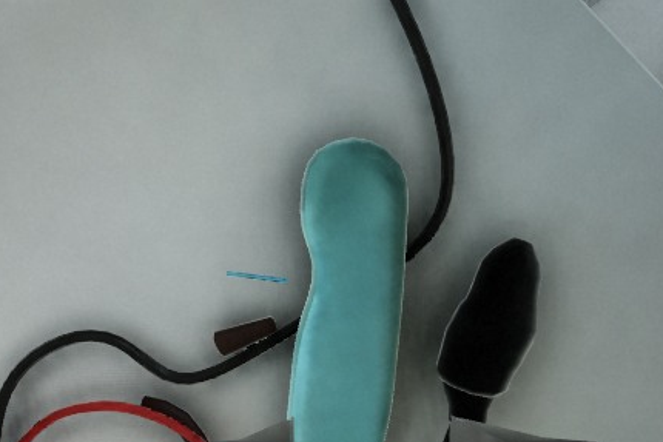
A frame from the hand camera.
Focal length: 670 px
the black taped cable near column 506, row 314 position wrt fingertips: Right: 1.4 inches / up: 0.6 inches / forward: 1.5 inches.
the teal handle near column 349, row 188 position wrt fingertips: Left: 0.1 inches / up: 1.7 inches / forward: 1.5 inches.
the dark brown cylinder near column 233, row 336 position wrt fingertips: Left: 1.2 inches / up: 0.2 inches / forward: 2.2 inches.
the spot at column 523, row 11 position wrt fingertips: Right: 1.7 inches / up: 3.5 inches / forward: 2.2 inches.
